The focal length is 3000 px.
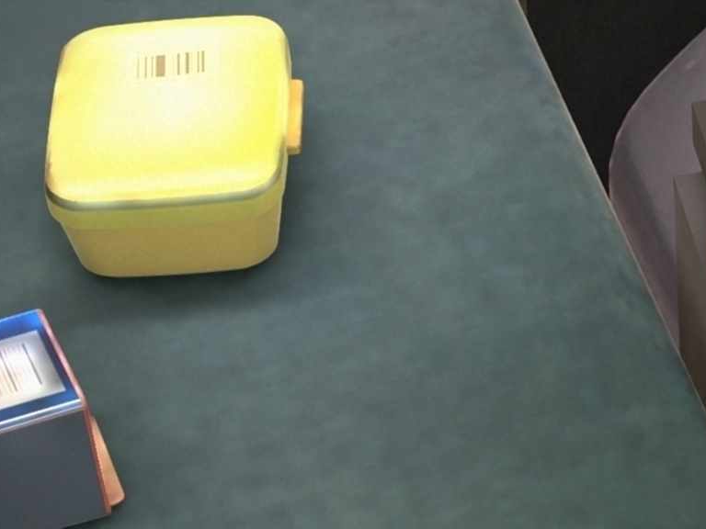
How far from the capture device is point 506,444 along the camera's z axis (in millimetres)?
909

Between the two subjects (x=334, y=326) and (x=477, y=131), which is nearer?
(x=334, y=326)

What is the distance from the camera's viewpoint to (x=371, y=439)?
91.7 cm

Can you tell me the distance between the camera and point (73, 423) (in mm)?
885

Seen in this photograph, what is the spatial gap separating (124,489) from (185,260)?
0.093m

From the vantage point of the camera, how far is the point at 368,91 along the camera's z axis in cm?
104.5

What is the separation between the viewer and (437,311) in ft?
3.140

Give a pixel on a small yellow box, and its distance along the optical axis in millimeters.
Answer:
[169, 130], 966 millimeters

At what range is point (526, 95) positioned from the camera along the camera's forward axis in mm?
1034

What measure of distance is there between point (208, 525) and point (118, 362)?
0.265 ft

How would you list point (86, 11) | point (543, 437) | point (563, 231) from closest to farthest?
point (543, 437)
point (563, 231)
point (86, 11)

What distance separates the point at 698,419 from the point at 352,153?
17.4 cm

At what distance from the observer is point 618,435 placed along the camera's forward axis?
90.8cm

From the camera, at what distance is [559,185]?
0.997m

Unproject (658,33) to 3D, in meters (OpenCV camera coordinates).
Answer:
(0.144, -0.109, 1.416)

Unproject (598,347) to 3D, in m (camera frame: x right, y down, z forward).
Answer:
(0.077, 0.026, 0.937)

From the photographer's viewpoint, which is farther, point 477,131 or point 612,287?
point 477,131

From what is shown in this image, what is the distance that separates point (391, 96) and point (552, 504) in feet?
0.673
